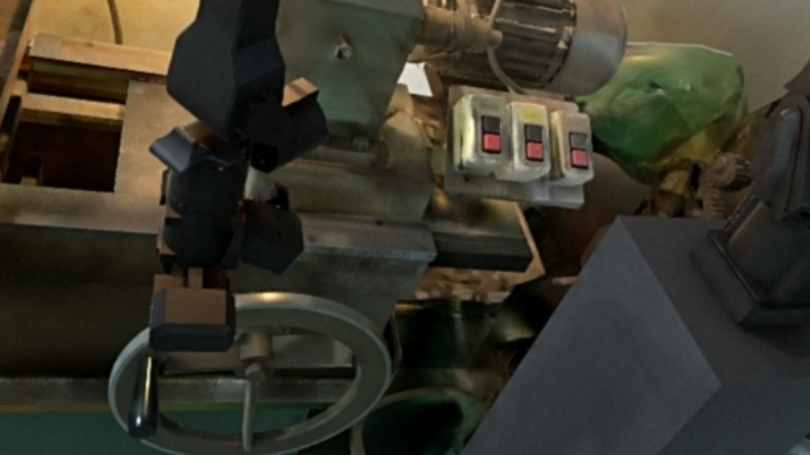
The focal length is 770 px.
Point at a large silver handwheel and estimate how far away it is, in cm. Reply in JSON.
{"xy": [136, 391], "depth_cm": 67.8}
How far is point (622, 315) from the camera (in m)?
0.541
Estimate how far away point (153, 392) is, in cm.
68.1
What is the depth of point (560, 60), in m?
0.984
